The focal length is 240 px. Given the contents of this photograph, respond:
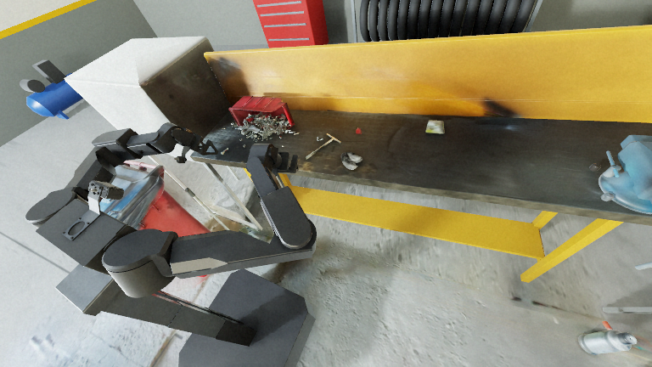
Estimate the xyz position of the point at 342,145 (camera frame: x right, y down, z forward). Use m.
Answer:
(0.075, -0.170, 1.076)

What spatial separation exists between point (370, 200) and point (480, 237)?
71.4cm

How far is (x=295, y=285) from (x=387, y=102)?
1374mm

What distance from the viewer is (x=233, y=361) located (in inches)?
50.78

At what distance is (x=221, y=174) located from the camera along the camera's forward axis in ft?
8.613

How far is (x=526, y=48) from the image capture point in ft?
2.645

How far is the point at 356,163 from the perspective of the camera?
0.993 m

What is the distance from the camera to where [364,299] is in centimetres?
158.9

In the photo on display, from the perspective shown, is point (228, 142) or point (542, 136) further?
point (228, 142)

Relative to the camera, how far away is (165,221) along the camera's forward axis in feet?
4.906

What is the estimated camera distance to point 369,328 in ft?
4.865

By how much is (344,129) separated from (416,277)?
113.9 centimetres

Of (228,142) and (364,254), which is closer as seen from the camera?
(228,142)

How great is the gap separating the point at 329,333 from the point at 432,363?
59.8cm

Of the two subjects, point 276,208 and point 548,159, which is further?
point 548,159

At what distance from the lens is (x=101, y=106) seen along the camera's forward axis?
4.545 feet

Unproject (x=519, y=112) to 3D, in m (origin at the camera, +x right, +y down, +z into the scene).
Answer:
(0.787, -0.288, 0.968)
